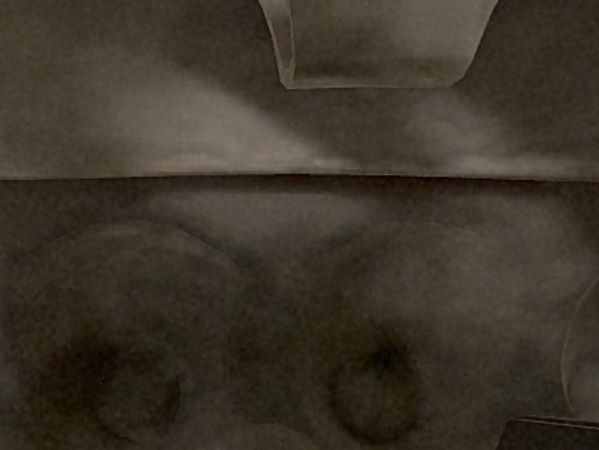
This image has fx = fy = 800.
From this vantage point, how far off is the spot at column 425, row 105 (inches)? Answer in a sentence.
The spot at column 425, row 105 appears at a camera distance of 5.1 inches.
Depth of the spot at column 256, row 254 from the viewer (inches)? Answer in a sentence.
The spot at column 256, row 254 is at a depth of 5.2 inches.
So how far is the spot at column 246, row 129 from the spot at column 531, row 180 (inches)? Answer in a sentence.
The direct distance between the spot at column 246, row 129 and the spot at column 531, row 180 works out to 2.0 inches.
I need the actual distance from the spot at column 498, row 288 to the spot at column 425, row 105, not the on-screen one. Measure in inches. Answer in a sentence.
From the spot at column 498, row 288 to the spot at column 425, row 105 it is 1.4 inches.
